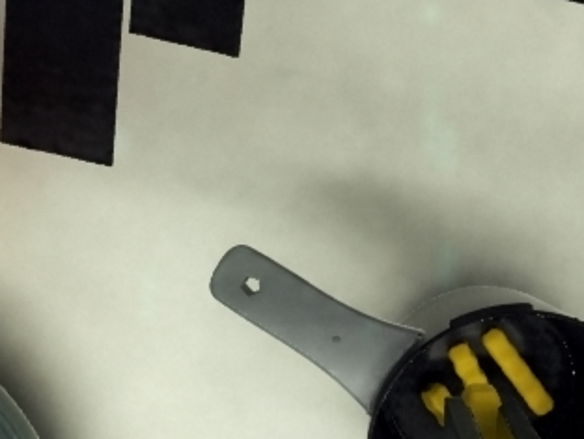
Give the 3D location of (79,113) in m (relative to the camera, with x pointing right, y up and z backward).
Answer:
(-0.090, 0.043, -0.279)

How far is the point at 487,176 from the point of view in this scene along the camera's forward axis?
25.0 cm

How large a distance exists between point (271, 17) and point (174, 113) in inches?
2.41

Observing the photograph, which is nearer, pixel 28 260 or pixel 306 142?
pixel 306 142

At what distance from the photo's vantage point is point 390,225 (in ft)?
0.845

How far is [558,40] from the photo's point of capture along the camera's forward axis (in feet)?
0.800

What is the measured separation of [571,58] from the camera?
0.797 feet

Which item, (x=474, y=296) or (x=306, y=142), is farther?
(x=306, y=142)

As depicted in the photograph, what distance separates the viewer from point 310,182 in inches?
10.36

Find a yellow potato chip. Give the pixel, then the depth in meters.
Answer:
[528,387], 0.231 meters

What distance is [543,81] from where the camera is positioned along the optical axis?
0.245 metres

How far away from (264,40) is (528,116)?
126mm

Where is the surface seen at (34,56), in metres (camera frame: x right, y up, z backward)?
(-0.107, 0.065, -0.281)

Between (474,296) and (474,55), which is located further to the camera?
(474,55)

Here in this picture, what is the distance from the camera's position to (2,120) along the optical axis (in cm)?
28.4

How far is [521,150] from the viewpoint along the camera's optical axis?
0.247 meters

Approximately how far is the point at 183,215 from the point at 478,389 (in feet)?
0.562

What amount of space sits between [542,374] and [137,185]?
0.715ft
